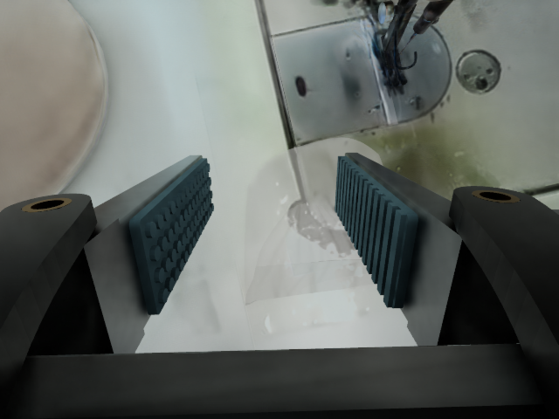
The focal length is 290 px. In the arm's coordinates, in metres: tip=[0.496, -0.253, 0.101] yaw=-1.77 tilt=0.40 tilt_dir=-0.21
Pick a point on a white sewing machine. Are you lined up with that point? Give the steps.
White sewing machine: pixel (394, 13)
Where the gripper would land: (274, 195)
Error right in the picture ≈ 0.059 m
Error up in the picture ≈ 0.084 m
Picture right, in the arm's axes = (cos(yaw), sin(yaw)) = (cos(-1.77), sin(-1.77)) = (-0.198, -0.980)
Picture up, in the arm's axes = (-sin(yaw), cos(yaw)) = (0.980, -0.198)
Move = error right × picture right + error up × picture up = 0.059 × (-0.198, -0.980) + 0.084 × (0.980, -0.198) = (0.071, -0.074) m
New position = tip + move = (0.496, -0.253) + (0.071, -0.074) = (0.567, -0.327) m
Length of the move = √(0.071² + (-0.074)²) = 0.103 m
Lined up (within 0.02 m)? 0.103 ≥ 0.02, so no
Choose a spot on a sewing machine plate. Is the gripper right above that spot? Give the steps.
Sewing machine plate: pixel (334, 74)
Where the gripper would land: (274, 195)
Error right in the picture ≈ 0.036 m
Error up in the picture ≈ 0.069 m
Picture right, in the arm's axes = (cos(yaw), sin(yaw)) = (cos(-1.77), sin(-1.77)) = (-0.198, -0.980)
Picture up, in the arm's axes = (-sin(yaw), cos(yaw)) = (0.980, -0.198)
Move = error right × picture right + error up × picture up = 0.036 × (-0.198, -0.980) + 0.069 × (0.980, -0.198) = (0.060, -0.049) m
New position = tip + move = (0.496, -0.253) + (0.060, -0.049) = (0.556, -0.302) m
Length of the move = √(0.060² + (-0.049)²) = 0.077 m
Lined up (within 0.02 m)? 0.077 ≥ 0.02, so no
